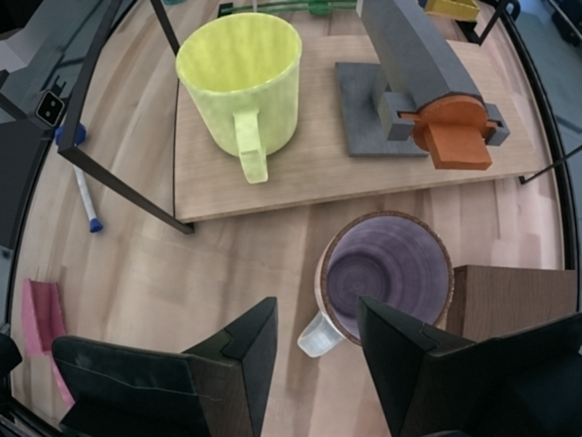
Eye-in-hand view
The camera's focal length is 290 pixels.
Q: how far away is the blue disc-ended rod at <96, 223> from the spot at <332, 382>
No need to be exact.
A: 11 in
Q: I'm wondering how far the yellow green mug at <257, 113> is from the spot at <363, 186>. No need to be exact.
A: 4 in
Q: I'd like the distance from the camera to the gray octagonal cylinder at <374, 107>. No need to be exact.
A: 10 in
